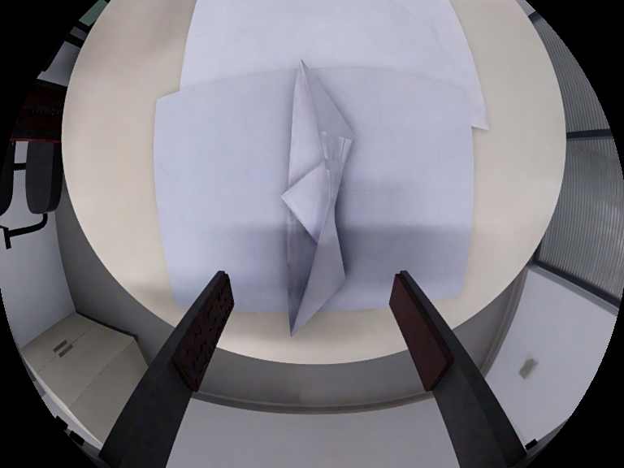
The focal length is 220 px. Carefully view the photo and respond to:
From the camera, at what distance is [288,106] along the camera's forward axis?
0.480 feet

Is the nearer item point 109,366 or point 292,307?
point 292,307

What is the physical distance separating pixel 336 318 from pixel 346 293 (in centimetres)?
2.8

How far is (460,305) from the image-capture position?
7.33 inches

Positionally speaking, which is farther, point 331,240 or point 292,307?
point 292,307

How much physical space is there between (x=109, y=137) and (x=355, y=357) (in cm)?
35.9

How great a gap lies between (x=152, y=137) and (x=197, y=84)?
0.212 feet

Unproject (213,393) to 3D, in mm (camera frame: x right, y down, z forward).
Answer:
(-672, 1087, 1100)

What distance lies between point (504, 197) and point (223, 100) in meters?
0.281

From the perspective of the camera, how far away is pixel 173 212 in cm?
16.5

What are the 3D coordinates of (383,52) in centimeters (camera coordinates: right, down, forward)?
(6.1, -15.6, 13.5)

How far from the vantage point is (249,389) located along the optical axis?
1.073 meters

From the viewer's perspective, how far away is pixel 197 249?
0.172 metres

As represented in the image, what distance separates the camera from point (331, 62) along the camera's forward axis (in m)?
0.139

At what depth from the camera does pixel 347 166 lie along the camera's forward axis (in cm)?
15.7

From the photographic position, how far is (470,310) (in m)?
0.188

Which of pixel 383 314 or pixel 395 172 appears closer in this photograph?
pixel 395 172
